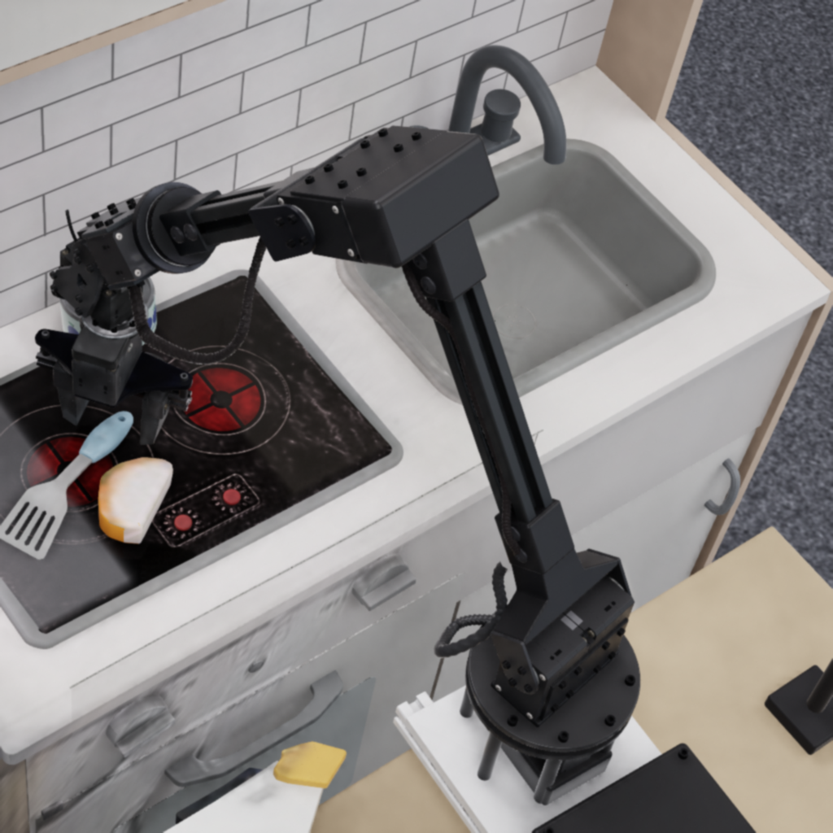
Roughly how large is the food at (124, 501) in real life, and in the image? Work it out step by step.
Actual span ≈ 5.7 cm
Edges: (107, 536), (148, 457)
Span in pixels = sqrt((148 - 107)^2 + (536 - 457)^2) = 89 px
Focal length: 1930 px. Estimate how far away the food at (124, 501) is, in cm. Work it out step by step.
Depth = focal length * actual span / span in pixels = 1930 * 5.7 / 89 = 123.6 cm
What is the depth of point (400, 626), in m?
1.399
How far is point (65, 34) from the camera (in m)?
1.048
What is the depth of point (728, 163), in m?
2.275
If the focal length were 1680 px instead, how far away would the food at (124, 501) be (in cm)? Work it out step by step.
Depth = focal length * actual span / span in pixels = 1680 * 5.7 / 89 = 107.6 cm
